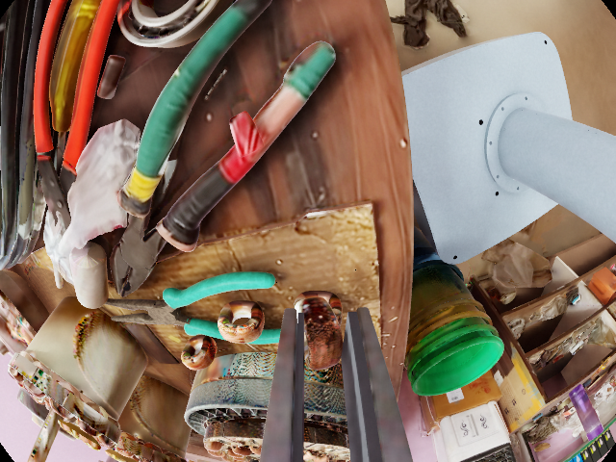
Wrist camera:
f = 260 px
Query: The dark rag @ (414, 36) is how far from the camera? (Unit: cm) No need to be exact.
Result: Roughly 60 centimeters from the viewpoint.
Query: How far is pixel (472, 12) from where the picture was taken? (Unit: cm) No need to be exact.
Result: Approximately 53 centimeters.
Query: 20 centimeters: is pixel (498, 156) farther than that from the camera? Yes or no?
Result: yes
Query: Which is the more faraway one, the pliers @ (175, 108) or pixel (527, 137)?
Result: Looks like pixel (527, 137).
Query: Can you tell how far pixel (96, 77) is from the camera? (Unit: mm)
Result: Pixel (96, 77) sits about 79 millimeters away.
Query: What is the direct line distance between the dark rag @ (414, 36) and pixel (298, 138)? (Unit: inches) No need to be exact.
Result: approx 32 inches
